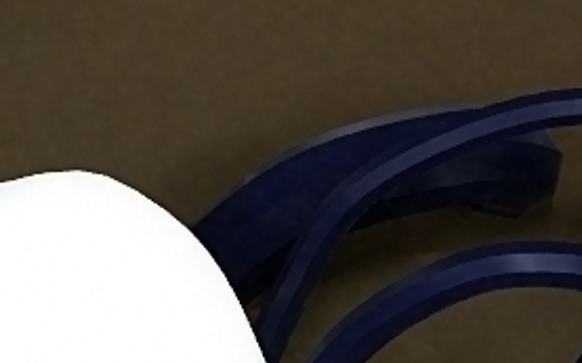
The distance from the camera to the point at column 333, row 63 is 28.5 in.
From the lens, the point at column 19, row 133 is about 28.1 in away.
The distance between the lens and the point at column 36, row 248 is 25.3 in.
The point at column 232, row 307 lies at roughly 25.2 in from the camera.
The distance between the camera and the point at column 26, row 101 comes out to 28.3 in.
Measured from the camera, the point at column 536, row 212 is 27.5 in away.
